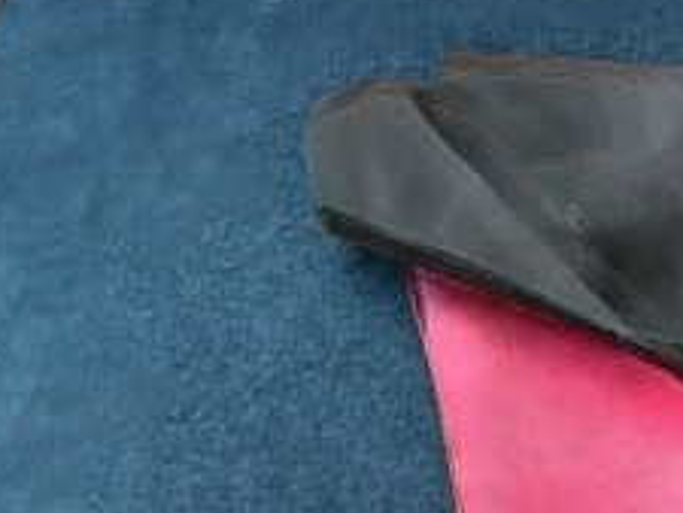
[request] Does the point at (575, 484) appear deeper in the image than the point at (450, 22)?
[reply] No
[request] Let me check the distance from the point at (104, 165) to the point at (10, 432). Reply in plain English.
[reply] Around 0.121 m, point to point.
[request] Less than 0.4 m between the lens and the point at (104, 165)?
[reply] No
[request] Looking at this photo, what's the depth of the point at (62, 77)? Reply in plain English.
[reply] Maybe 0.912 m.
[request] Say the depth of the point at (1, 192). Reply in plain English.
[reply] 0.893 m, roughly.
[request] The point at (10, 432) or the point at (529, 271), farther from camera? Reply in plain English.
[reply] The point at (10, 432) is further away.
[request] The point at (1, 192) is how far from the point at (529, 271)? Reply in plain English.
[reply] Around 0.274 m.
